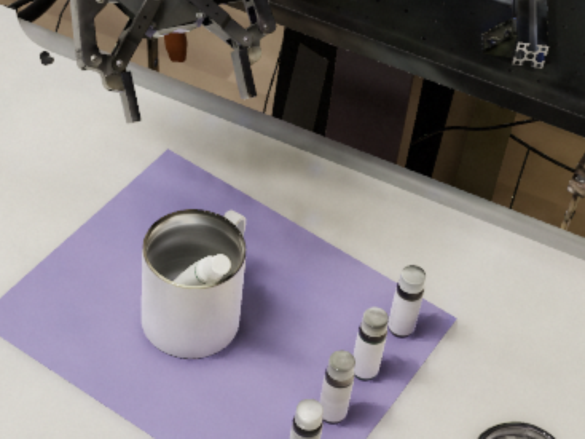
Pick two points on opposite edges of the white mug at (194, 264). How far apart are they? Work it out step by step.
Actual size ≈ 12.7 cm
Edges: (194, 209), (194, 358)
Apparent size = 358 − 209 = 149 px
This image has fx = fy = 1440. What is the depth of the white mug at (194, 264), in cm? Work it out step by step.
Depth = focal length × actual size / apparent size = 1440 × 12.7 / 149 = 122.7 cm
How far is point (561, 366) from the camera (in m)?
1.283
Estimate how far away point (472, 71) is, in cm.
139.3
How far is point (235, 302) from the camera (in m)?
1.204
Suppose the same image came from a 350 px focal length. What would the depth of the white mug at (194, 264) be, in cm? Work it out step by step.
Depth = focal length × actual size / apparent size = 350 × 12.7 / 149 = 29.8 cm
